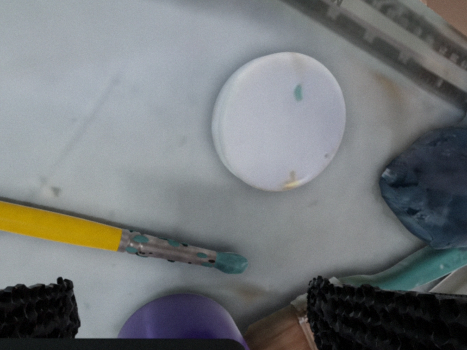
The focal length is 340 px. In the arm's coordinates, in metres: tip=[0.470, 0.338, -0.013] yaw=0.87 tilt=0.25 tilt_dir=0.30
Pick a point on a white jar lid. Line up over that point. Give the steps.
White jar lid: pixel (280, 129)
Going straight down, the gripper lands at: (165, 222)
Error right in the picture ~ 0.057 m
Error up in the picture ~ 0.052 m
Picture right, in the arm's axes = (cos(yaw), sin(yaw)) = (cos(0.87), sin(0.87)) = (0.645, 0.764)
Picture up, in the arm's axes = (-sin(yaw), cos(yaw)) = (-0.764, 0.645)
Move = error right * picture right + error up * picture up = 0.057 * (0.645, 0.764) + 0.052 * (-0.764, 0.645) = (-0.003, 0.077) m
Goal = tip + move = (0.470, 0.338) + (-0.003, 0.077) = (0.467, 0.415) m
Distance to move = sqrt((-0.003)**2 + 0.077**2) = 0.077 m
Lined up to begin with (within 0.02 m)? 0.077 >= 0.02, so no
